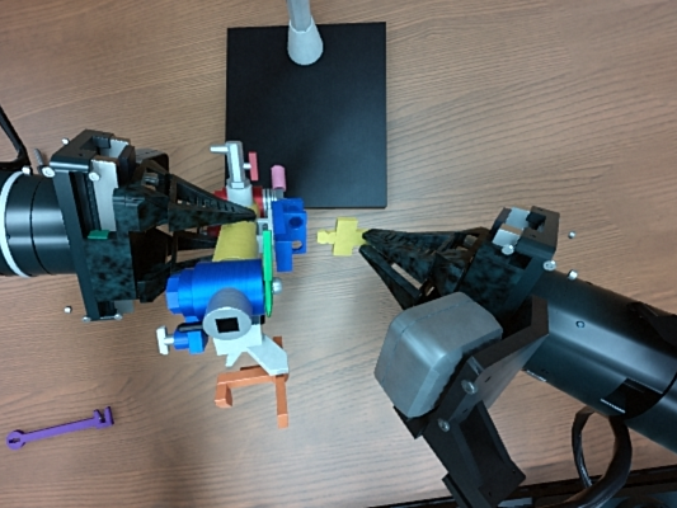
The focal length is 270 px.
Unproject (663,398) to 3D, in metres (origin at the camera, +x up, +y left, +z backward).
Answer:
(-0.057, -0.128, -0.114)

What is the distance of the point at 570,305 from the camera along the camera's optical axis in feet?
0.427

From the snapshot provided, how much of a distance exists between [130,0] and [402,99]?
38.9 cm

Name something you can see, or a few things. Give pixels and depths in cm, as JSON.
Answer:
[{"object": "blue fitting", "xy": [177, 283], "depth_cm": 13.5}, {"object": "green bar", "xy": [269, 288], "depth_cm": 14.4}, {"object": "rod", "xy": [97, 419], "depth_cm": 32.9}, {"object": "silver metal fitting", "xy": [234, 158], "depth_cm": 19.3}, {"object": "cylinder", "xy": [217, 306], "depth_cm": 12.2}, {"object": "yellow cross-shaped block", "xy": [337, 236], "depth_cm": 19.9}]

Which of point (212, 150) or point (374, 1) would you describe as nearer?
point (212, 150)

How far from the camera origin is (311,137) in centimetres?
33.1

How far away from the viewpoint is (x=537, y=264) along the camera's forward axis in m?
0.117

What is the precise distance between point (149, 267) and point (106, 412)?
1.000ft

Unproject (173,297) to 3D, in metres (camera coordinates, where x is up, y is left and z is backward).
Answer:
(-0.022, 0.084, -0.133)

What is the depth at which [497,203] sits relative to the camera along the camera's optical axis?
34.4 cm

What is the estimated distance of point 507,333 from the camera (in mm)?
139

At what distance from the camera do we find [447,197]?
0.344 metres

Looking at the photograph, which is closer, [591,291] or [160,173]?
[591,291]

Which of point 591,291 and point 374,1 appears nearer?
point 591,291

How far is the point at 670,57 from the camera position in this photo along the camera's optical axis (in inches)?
13.77

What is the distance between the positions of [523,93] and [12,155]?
67.3 cm

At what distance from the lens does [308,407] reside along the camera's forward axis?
0.335 meters

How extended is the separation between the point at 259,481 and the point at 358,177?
0.395 m
